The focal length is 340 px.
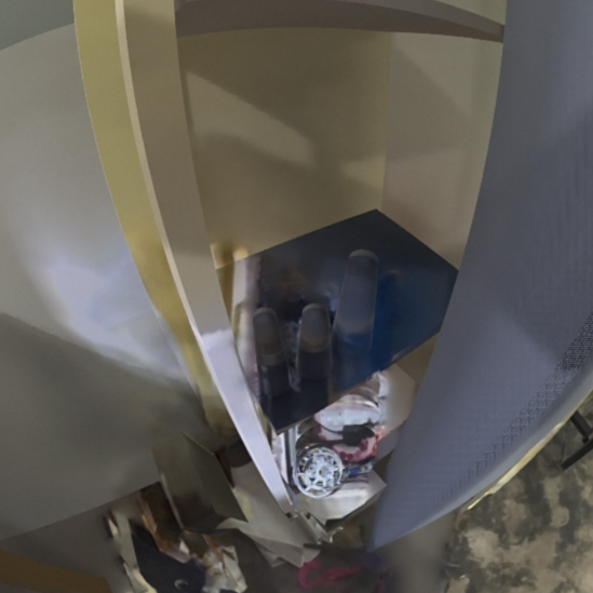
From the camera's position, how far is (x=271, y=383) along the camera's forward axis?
0.44 metres

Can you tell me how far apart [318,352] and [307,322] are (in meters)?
0.06

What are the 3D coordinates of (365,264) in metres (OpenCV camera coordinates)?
(0.083, -0.039, 0.398)

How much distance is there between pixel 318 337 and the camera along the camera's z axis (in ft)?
1.38

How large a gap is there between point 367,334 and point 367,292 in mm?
87

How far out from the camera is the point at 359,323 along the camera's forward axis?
17.87 inches

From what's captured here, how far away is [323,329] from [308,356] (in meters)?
0.05

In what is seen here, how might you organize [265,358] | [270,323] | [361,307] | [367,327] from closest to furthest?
[270,323], [265,358], [361,307], [367,327]

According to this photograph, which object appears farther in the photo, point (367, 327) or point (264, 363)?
point (367, 327)

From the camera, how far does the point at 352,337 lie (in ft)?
1.56

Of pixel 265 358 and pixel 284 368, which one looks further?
pixel 284 368

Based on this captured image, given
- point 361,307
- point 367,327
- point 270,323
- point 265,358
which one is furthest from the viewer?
point 367,327

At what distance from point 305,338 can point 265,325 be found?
8.2cm

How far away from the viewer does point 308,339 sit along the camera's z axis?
0.43m

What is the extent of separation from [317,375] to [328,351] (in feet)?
0.14

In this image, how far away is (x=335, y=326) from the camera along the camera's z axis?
48.9cm

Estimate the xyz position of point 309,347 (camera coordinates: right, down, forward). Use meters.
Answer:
(0.016, 0.066, 0.436)

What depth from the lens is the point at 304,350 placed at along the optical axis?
17.56 inches

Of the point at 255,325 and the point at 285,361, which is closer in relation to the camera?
the point at 255,325

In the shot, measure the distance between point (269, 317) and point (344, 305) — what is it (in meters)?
0.12

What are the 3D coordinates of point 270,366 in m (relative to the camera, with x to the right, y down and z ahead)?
(-0.033, 0.088, 0.416)

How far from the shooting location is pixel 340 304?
0.45m

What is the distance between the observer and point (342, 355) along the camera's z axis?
50.8cm
